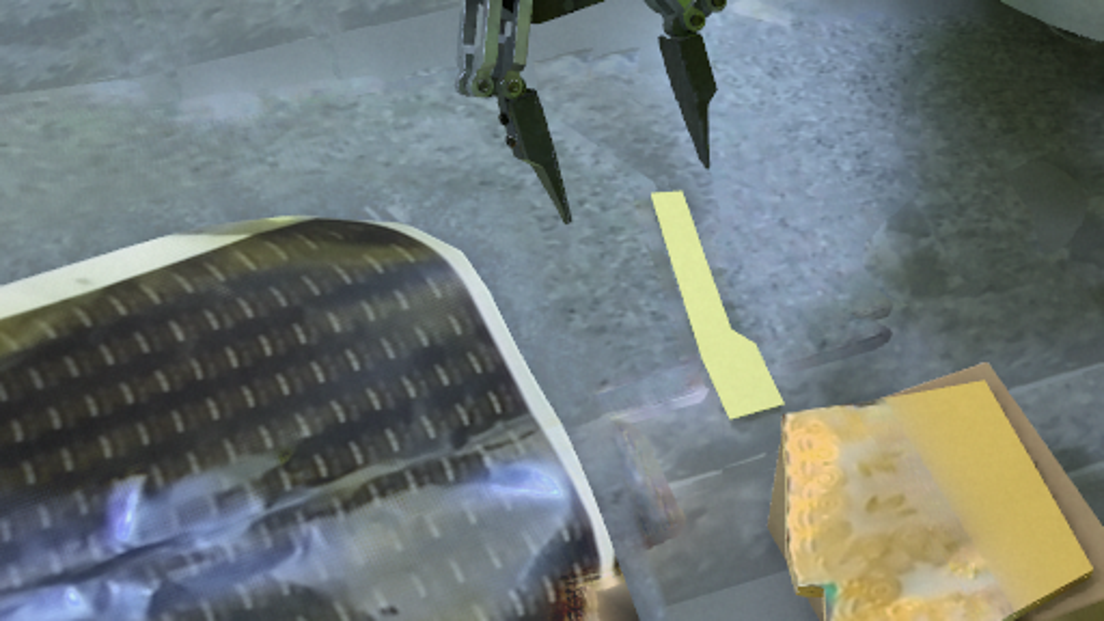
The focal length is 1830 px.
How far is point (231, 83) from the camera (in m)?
1.134
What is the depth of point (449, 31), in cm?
116.2
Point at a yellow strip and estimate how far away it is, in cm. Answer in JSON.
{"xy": [732, 354], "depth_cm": 99.2}
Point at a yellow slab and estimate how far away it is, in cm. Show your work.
Position in the image: (908, 468)
Opposite edges: (785, 535), (1047, 491)
Size in pixels = √((1047 − 785)² + (535 − 491)²) = 266 px
Real size ≈ 12.2 cm
Distance = focal length × real size / size in pixels = 1830 × 12.2 / 266 = 83.9 cm
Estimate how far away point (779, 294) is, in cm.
102.3
